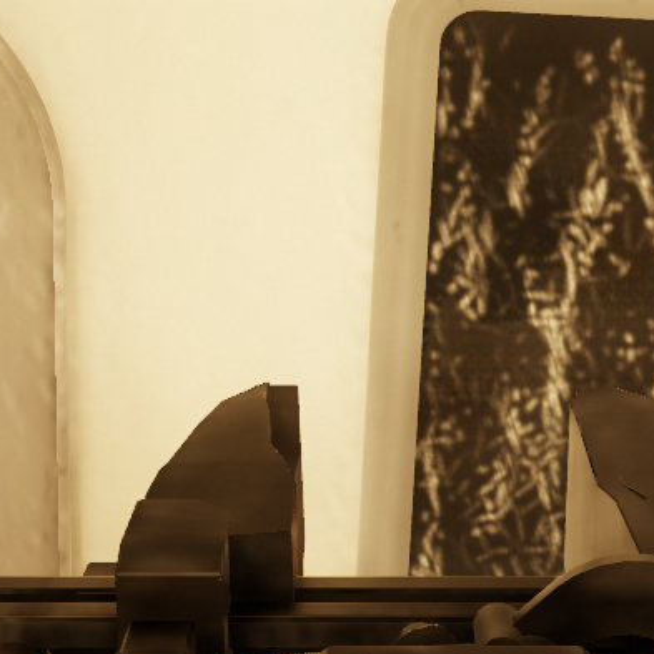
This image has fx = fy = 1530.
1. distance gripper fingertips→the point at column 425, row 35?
0.070 m
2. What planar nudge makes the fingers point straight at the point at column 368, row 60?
left: 0.009 m / up: 0.048 m
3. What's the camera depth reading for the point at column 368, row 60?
0.237 m
